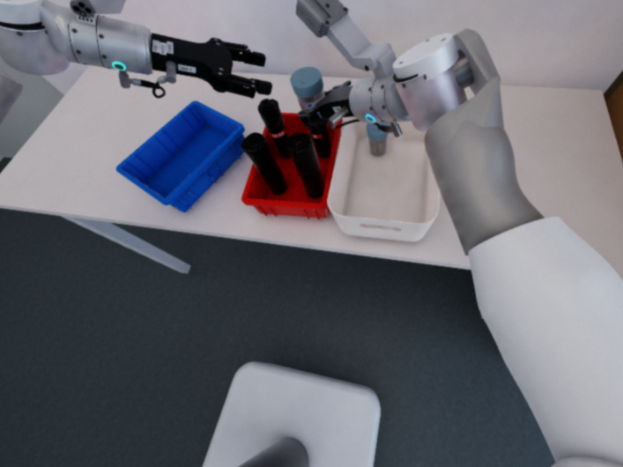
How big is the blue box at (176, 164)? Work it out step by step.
Physical size ≈ 24.2 cm
Opposite edges: (148, 193), (224, 115)
Size in pixels = √((224 − 148)² + (193 − 115)²) = 109 px
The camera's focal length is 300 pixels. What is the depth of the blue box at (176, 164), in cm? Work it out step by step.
Depth = focal length × physical size ÷ size in pixels = 300 × 24.2 ÷ 109 = 66.6 cm
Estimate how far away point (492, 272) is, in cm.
21.0
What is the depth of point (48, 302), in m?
1.38
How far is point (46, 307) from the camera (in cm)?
137.3
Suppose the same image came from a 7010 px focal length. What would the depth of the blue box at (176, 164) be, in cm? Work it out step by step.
Depth = focal length × physical size ÷ size in pixels = 7010 × 24.2 ÷ 109 = 1556.3 cm
